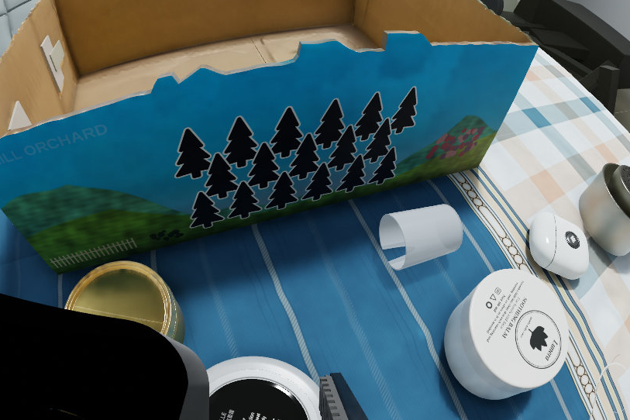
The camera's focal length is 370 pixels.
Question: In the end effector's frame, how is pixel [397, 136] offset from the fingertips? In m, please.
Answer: Right: 0.091 meters / up: 0.112 meters / forward: 0.094 meters

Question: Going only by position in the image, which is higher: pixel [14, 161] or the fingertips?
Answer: Pixel [14, 161]

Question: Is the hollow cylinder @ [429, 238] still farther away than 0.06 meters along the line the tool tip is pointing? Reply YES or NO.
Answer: YES

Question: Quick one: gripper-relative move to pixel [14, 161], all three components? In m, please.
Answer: Left: 0.106 meters / up: 0.086 meters / forward: 0.023 meters

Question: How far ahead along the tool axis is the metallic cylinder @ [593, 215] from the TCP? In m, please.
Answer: 0.109 meters

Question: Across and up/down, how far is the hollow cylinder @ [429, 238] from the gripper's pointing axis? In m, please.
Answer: Right: 0.105 meters / up: 0.050 meters

